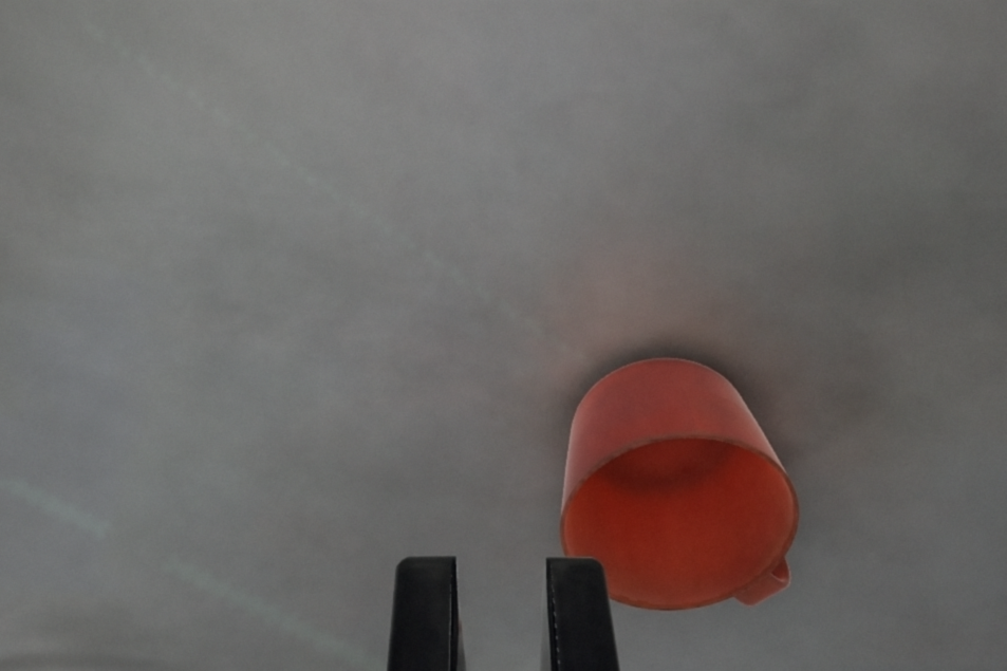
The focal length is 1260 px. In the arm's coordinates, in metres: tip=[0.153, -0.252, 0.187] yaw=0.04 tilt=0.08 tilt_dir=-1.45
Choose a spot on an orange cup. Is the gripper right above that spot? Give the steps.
Orange cup: at (676, 434)
Spot straight below the gripper: (475, 81)
Offset right in the picture ≈ 0.046 m
Offset up in the picture ≈ -0.069 m
Picture right, in the arm's axes = (cos(yaw), sin(yaw)) = (cos(0.04), sin(0.04)) = (0.999, 0.040)
Picture up, in the arm's axes = (-sin(yaw), cos(yaw)) = (-0.040, 0.999)
Move = offset right × picture right + offset up × picture up = 0.046 × (0.999, 0.040) + (-0.069) × (-0.040, 0.999) = (0.049, -0.067) m
Target = tip + move = (0.153, -0.252) + (0.049, -0.067) = (0.202, -0.319) m
Distance to move = √(0.049² + (-0.067)²) = 0.083 m
Lined up (within 0.02 m)? 0.083 ≥ 0.02, so no
